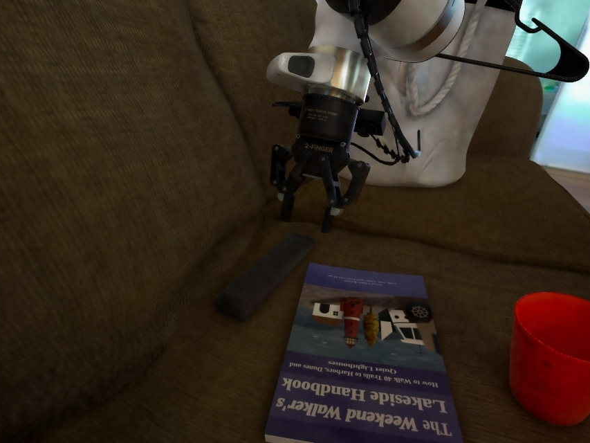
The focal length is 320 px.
Tell me if the black clothes hanger located at <568, 64> is nearer to the camera than 7.9in.
Answer:
No.
I need to know: is the spot at <151, 187> over 22in from the camera?
Answer:
No.
I'm trying to figure out if the spot at <86, 234> or the dark grey remote control located at <270, 266> is closer to the camera. Which?
Answer:
The spot at <86, 234>.
Tell me the distance from the camera to the red cup located at <575, 377>. (in inches) Roughly is fine.
Answer:
8in.
Is the spot at <358, 163> or the spot at <548, 255> the nearer one?
Answer:
The spot at <358, 163>.
